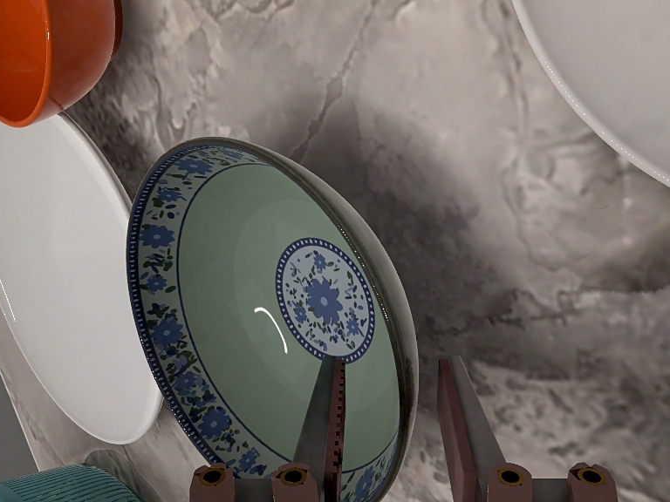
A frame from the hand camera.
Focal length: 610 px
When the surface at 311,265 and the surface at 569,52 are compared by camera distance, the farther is the surface at 311,265.
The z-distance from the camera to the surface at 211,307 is 11.5 inches.
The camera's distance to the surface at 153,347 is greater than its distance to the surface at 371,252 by 4.1 inches.
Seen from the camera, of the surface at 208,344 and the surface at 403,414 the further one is the surface at 208,344.
